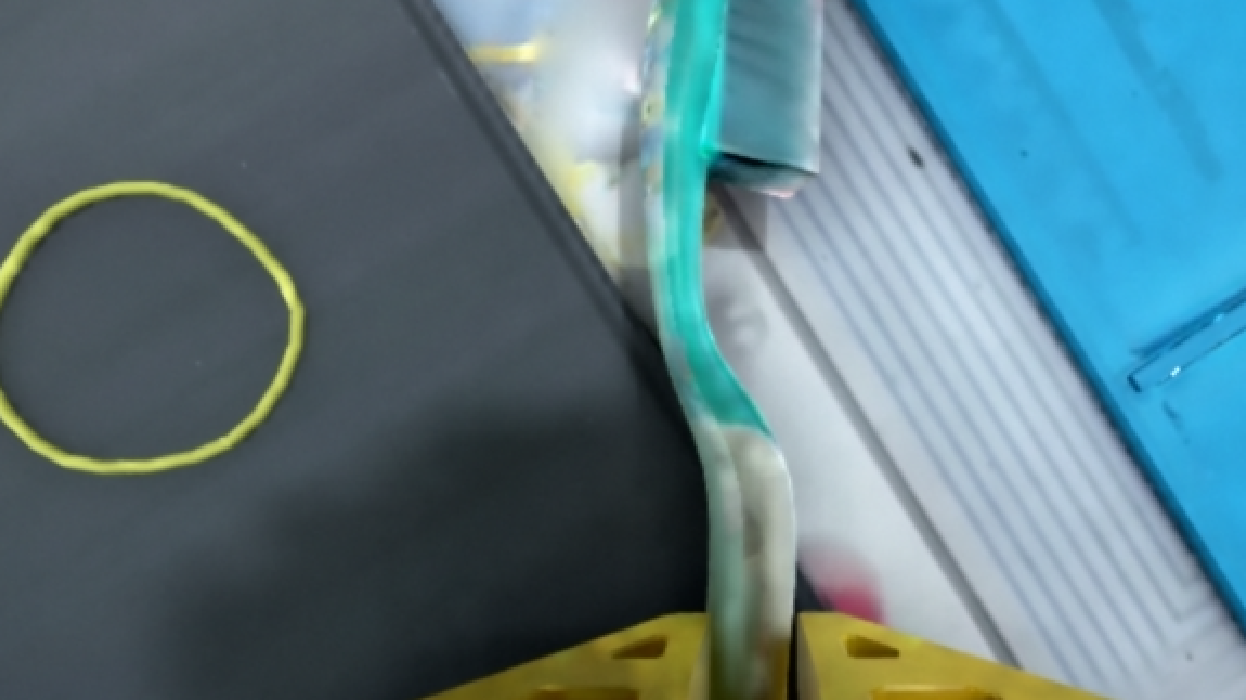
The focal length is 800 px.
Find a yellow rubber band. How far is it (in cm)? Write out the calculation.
Position in the image: (61, 211)
Edge pixels: (54, 461), (223, 208)
Span in pixels = √((223 - 54)² + (461 - 208)²) = 304 px
Actual span ≈ 4.4 cm
Depth = focal length × actual span / span in pixels = 800 × 4.4 / 304 = 11.6 cm
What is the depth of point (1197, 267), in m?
0.121
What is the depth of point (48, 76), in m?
0.122
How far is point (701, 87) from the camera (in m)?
0.097
